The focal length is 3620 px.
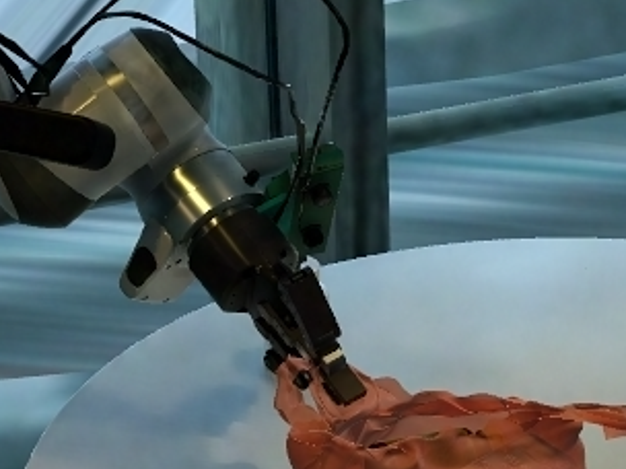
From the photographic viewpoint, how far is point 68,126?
7.185 ft

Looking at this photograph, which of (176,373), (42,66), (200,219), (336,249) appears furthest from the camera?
(336,249)

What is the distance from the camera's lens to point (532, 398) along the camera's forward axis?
9.856 feet

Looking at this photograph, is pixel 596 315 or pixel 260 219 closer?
pixel 260 219

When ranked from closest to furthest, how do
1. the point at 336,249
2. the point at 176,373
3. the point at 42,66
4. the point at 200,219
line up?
the point at 42,66, the point at 200,219, the point at 176,373, the point at 336,249

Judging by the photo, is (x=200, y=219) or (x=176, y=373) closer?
(x=200, y=219)

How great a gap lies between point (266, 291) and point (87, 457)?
0.240 m

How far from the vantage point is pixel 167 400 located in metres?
3.005

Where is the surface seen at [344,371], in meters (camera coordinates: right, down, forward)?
(0.024, 0.105, 2.775)

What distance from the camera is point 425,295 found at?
316.7 cm

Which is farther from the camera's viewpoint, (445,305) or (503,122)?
(503,122)

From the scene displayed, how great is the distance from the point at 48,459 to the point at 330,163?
1.123 feet

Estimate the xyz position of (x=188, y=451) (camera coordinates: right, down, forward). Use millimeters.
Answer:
(-101, 176, 2930)

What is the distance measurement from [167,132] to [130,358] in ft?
1.151

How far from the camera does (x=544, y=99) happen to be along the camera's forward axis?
12.526 ft

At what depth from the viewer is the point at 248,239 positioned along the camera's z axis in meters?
2.798

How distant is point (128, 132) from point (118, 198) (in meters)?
0.935

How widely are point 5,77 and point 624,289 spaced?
2.285ft

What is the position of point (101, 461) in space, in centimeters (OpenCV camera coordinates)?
(-17.0, 18.3, 291.6)

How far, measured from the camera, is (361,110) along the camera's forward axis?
3.685 metres

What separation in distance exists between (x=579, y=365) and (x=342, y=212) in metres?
0.718

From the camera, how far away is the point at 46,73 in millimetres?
2739

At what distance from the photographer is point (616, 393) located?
3.009 m
